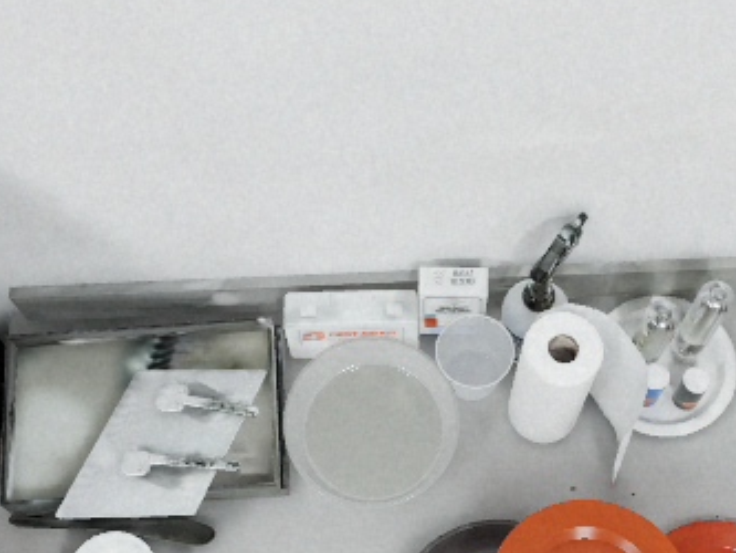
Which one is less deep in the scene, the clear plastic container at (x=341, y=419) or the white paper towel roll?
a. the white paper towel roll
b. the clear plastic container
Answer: a
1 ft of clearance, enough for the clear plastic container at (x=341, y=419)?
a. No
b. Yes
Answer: b
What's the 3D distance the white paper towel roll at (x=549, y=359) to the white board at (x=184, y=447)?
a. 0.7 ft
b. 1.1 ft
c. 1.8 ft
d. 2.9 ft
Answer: c
